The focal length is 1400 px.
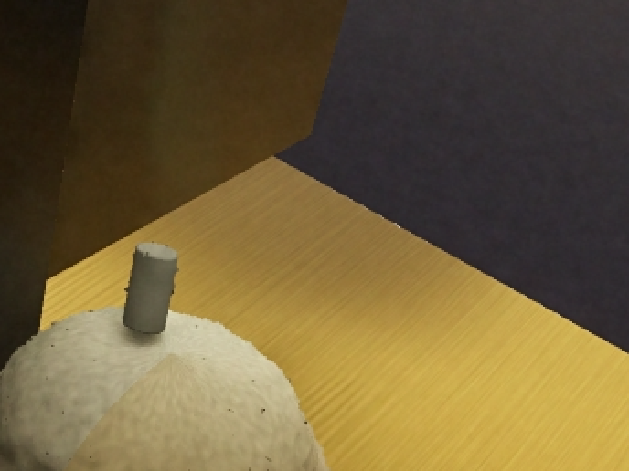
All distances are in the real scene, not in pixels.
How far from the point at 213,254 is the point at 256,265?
2.8cm

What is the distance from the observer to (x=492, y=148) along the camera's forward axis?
2566 millimetres

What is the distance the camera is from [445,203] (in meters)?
2.38

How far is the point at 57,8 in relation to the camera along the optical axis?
46.9 centimetres

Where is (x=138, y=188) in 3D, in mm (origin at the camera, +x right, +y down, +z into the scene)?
(-79, -21, 628)

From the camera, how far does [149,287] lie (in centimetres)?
51.5

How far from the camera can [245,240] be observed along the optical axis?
0.89m

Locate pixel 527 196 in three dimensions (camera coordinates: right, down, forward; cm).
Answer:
(36.9, -6.7, 246.2)

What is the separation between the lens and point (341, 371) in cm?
81.0

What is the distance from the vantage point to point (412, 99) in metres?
2.64

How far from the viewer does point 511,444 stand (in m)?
0.80

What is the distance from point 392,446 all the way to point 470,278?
181 millimetres

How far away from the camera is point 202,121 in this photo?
646 mm

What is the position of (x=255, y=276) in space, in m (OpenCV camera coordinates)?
(-0.037, 0.025, 0.862)

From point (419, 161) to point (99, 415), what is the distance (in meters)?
2.00

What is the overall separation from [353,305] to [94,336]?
356 millimetres

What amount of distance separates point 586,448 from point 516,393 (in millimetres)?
52
